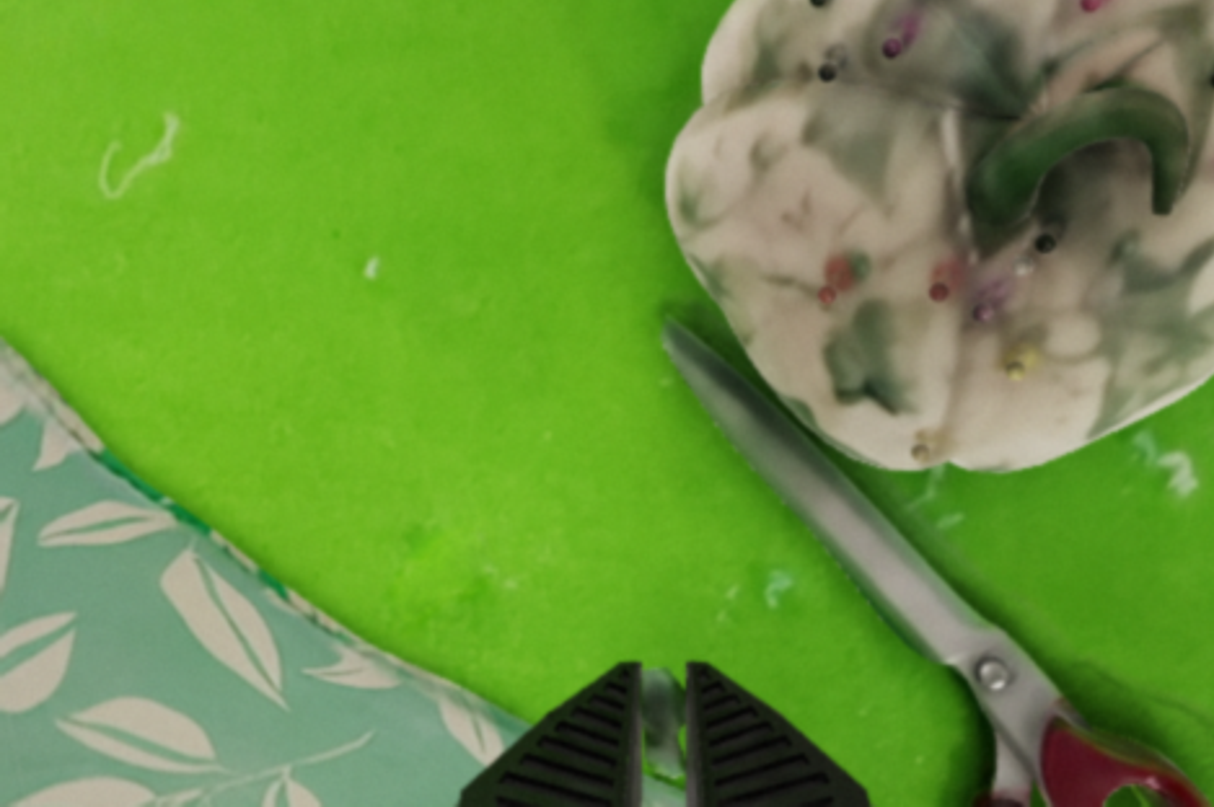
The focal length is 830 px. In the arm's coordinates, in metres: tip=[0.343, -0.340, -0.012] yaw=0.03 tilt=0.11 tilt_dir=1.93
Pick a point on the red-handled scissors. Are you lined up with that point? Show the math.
Red-handled scissors: pixel (889, 585)
Where the gripper would land: (671, 619)
Error right in the picture: about 0.055 m
Error up in the picture: about 0.011 m
Picture right, in the arm's axes = (cos(yaw), sin(yaw)) = (cos(0.03), sin(0.03)) = (1.000, 0.030)
Picture up, in the arm's axes = (-sin(yaw), cos(yaw)) = (-0.030, 1.000)
Move = error right * picture right + error up * picture up = 0.055 * (1.000, 0.030) + 0.011 * (-0.030, 1.000) = (0.055, 0.013) m
Target = tip + move = (0.343, -0.340) + (0.055, 0.013) = (0.398, -0.327) m
Length of the move = sqrt(0.055^2 + 0.013^2) = 0.057 m
Lined up (within 0.02 m)? 0.057 >= 0.02, so no
